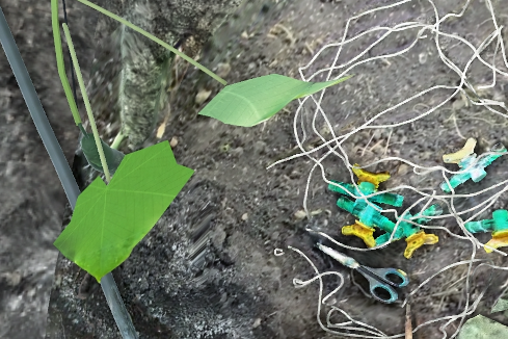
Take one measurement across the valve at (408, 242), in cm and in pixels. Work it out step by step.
Actual size ≈ 4.3 cm
Edge pixels: (404, 255), (415, 224)
Size in the image = √((415 - 404)² + (255 - 224)²) = 33 px
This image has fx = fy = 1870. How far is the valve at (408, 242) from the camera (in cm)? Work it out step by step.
Distance = focal length × actual size / size in the image = 1870 × 4.3 / 33 = 243.7 cm
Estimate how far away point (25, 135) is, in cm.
246.3
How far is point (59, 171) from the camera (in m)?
2.412
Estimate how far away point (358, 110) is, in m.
2.555
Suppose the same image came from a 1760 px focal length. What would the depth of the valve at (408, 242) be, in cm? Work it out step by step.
Distance = focal length × actual size / size in the image = 1760 × 4.3 / 33 = 229.3 cm
